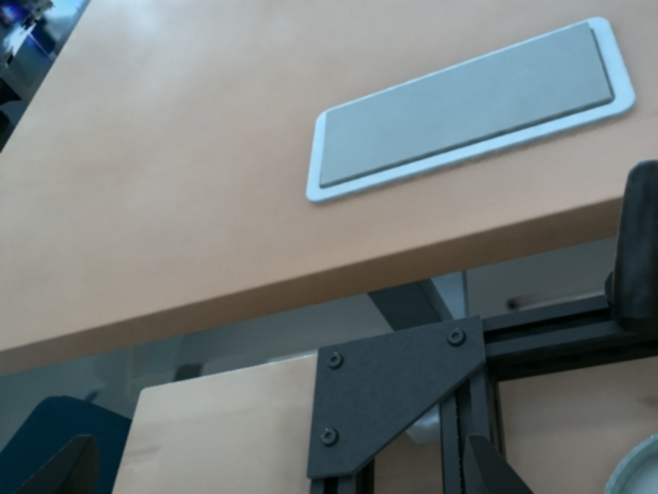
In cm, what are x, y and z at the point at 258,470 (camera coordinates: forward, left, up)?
(30.1, 3.2, -10.1)

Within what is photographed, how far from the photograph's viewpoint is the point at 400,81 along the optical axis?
1.418 feet

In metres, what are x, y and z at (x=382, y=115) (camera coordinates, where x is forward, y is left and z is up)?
(0.404, -0.033, 0.080)

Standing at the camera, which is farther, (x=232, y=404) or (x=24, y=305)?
(x=24, y=305)

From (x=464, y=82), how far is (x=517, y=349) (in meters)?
0.187

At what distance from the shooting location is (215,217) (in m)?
0.431

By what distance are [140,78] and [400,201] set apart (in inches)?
14.51

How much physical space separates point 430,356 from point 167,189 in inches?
10.86

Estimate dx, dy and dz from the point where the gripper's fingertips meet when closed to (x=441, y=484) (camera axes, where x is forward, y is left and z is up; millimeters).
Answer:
(113, -54, -46)

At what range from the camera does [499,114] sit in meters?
0.360

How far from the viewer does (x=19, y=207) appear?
0.572 m

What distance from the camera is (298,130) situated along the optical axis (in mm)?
451

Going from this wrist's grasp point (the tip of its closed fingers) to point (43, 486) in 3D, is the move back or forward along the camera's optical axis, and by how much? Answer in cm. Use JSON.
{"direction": "back", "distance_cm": 1.9}

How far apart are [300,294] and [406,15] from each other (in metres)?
0.233

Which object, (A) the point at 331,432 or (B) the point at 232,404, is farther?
(B) the point at 232,404

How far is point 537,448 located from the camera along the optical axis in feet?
0.822

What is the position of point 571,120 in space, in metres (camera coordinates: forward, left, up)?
(0.337, -0.123, 0.064)

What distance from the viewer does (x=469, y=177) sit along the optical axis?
13.75 inches

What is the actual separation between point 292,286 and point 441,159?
4.23 inches

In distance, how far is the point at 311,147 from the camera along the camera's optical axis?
1.414 ft

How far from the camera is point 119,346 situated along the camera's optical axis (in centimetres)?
43.1

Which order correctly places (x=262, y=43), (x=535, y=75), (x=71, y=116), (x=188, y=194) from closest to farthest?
(x=535, y=75), (x=188, y=194), (x=262, y=43), (x=71, y=116)

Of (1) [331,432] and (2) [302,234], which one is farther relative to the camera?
(2) [302,234]

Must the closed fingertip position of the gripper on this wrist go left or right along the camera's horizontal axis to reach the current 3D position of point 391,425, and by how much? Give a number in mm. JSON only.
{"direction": "right", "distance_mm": 35}

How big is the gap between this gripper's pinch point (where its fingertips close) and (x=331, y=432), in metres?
0.123

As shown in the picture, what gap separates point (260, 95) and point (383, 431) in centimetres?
31.8

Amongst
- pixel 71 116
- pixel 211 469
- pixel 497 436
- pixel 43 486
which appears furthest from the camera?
pixel 71 116
